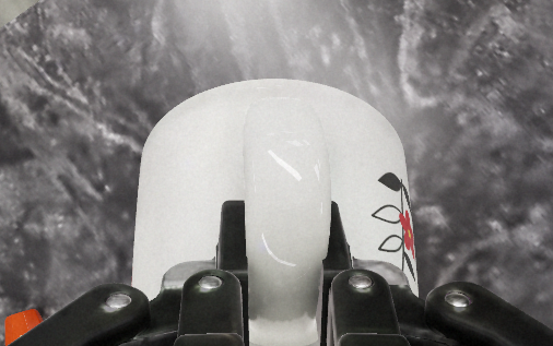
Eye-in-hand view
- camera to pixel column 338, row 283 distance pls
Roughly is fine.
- The camera is 14 cm from pixel column 338, row 283.
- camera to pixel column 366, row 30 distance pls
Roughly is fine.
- The camera is 35 cm from pixel column 366, row 30.
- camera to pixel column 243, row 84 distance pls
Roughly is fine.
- The camera is 22 cm from pixel column 243, row 84.
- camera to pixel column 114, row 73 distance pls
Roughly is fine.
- The camera is 34 cm from pixel column 114, row 73.
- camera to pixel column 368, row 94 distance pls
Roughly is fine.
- The camera is 34 cm from pixel column 368, row 94.
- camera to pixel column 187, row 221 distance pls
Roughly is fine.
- The camera is 20 cm from pixel column 187, row 221.
